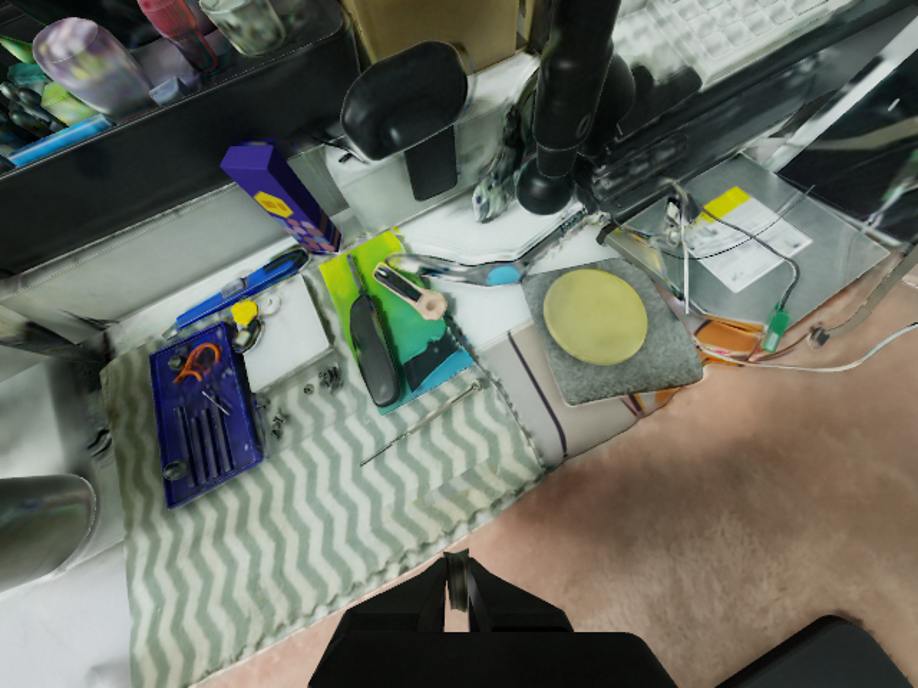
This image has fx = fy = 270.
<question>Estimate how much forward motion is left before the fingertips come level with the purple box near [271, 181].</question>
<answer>I'd say 2 centimetres.</answer>
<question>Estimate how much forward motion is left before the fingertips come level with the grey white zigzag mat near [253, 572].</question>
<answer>I'd say 6 centimetres.</answer>
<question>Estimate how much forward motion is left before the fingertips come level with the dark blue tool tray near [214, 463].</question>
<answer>I'd say 6 centimetres.</answer>
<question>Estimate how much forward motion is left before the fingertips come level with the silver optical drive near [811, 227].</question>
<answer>I'd say 4 centimetres.</answer>
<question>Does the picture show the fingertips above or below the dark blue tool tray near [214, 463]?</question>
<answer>The fingertips appear below the dark blue tool tray near [214, 463] in the picture.</answer>
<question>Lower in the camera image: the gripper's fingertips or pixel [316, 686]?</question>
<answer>In the camera image, pixel [316, 686] appears lower than the gripper's fingertips.</answer>
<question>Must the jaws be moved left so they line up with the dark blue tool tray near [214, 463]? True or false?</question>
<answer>true</answer>
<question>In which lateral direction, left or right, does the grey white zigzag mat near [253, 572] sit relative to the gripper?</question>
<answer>It's left for the grey white zigzag mat near [253, 572].</answer>
